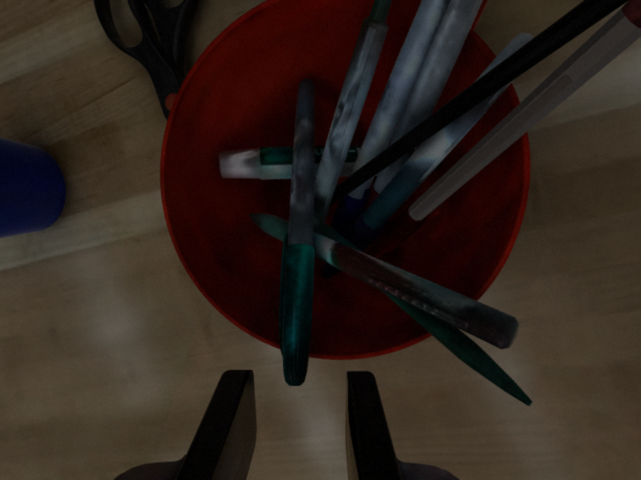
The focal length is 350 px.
**Question:** The spot at <236, 1> to the translucent grey pen at <489, 331>, how far? Answer in a sentence.
**Answer:** The 3D distance between the spot at <236, 1> and the translucent grey pen at <489, 331> comes to 227mm.

**Question:** Quick one: the whitish grey pen at <348, 111> nearer the lens than the pale pinkish pen at <615, 43>?
**Answer:** no

**Question:** Which object has the greater depth, the spot at <295, 451> or the translucent grey pen at <489, 331>? Answer in a sentence.
**Answer:** Of the pair the spot at <295, 451> and the translucent grey pen at <489, 331>, the one farther out is the spot at <295, 451>.

**Question:** Does the camera see the spot at <23, 154> at a greater distance than the black pen at <473, 96>?
**Answer:** yes

**Question:** Please identify which of the spot at <353, 138> and the spot at <383, 352> is nearest the camera. Answer in a sentence.
**Answer:** Between the spot at <353, 138> and the spot at <383, 352>, the one closer to the camera is the spot at <383, 352>.

**Question:** How far off is the spot at <512, 217> from whoever took this picture? Answer in a sentence.
**Answer:** Measured from the camera, the spot at <512, 217> is 120mm away.

